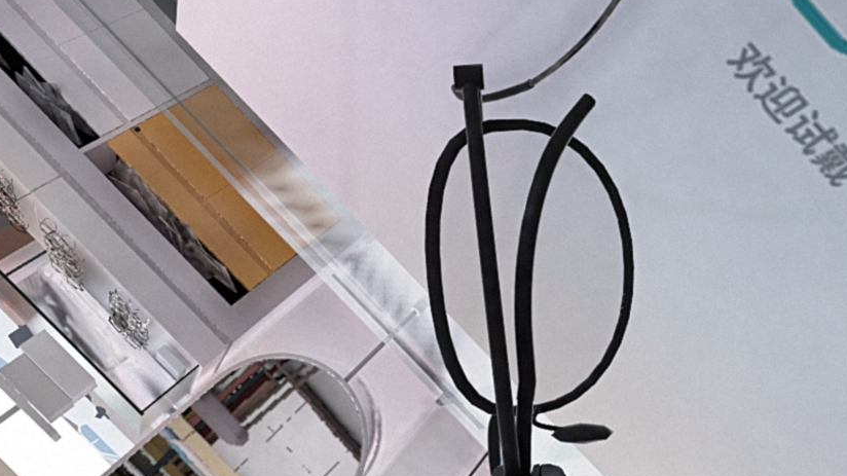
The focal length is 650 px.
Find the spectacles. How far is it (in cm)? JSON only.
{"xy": [532, 263], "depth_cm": 9.5}
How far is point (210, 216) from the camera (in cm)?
185.8
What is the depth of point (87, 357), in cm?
160.0
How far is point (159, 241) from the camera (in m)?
1.775
